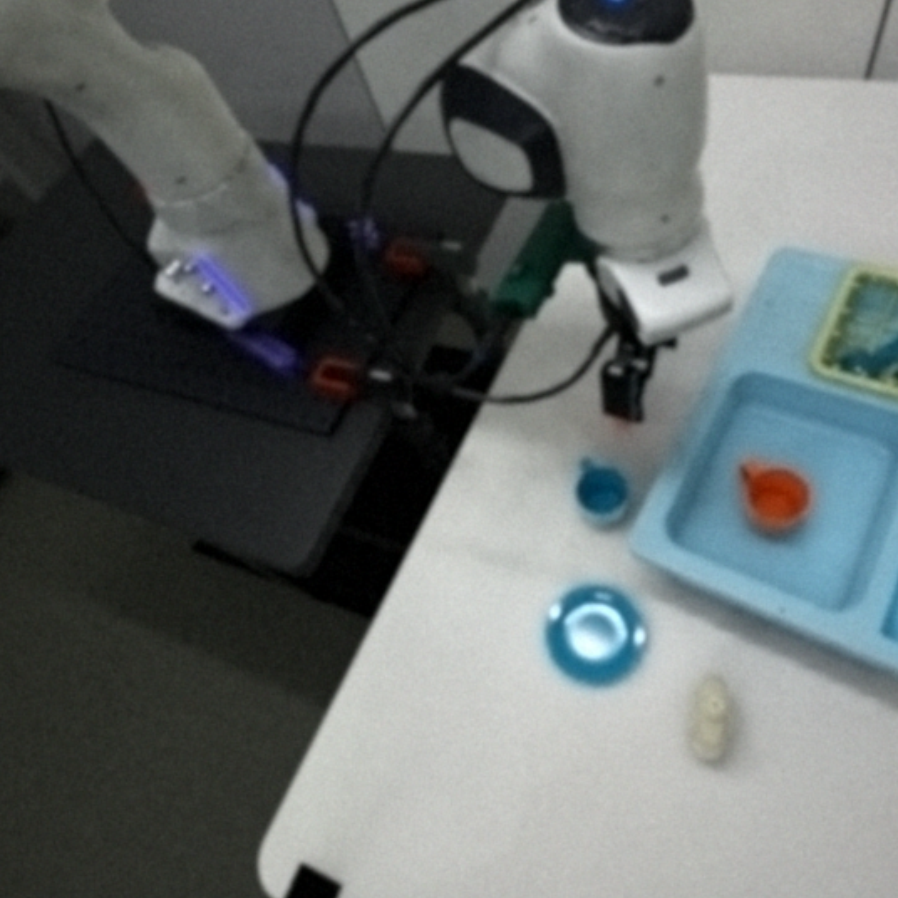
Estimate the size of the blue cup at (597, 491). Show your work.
Actual size ≈ 5.7 cm
Edge pixels: (576, 482), (624, 504)
Size in pixels = sqrt((624 - 576)^2 + (504 - 482)^2) = 53 px
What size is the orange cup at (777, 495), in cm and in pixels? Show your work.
Actual size ≈ 5.9 cm
Edge pixels: (771, 467), (785, 529)
Size in pixels = sqrt((785 - 771)^2 + (529 - 467)^2) = 64 px
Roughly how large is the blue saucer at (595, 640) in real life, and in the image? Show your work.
Actual size ≈ 9.7 cm
Edge pixels: (593, 584), (593, 683)
Size in pixels = 683 - 584 = 99 px
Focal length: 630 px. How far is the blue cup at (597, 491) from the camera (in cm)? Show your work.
Depth = focal length * actual size / size in pixels = 630 * 5.7 / 53 = 67.8 cm
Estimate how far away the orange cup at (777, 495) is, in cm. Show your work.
Depth = focal length * actual size / size in pixels = 630 * 5.9 / 64 = 58.1 cm
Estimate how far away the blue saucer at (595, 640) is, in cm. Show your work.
Depth = focal length * actual size / size in pixels = 630 * 9.7 / 99 = 61.7 cm
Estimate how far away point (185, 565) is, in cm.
156.0
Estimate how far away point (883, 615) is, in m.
0.507
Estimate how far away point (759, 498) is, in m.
0.620
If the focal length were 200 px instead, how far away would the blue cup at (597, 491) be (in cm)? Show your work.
Depth = focal length * actual size / size in pixels = 200 * 5.7 / 53 = 21.5 cm
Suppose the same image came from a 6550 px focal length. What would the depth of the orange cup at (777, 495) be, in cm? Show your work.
Depth = focal length * actual size / size in pixels = 6550 * 5.9 / 64 = 603.8 cm
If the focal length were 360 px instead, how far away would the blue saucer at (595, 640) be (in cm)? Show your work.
Depth = focal length * actual size / size in pixels = 360 * 9.7 / 99 = 35.3 cm
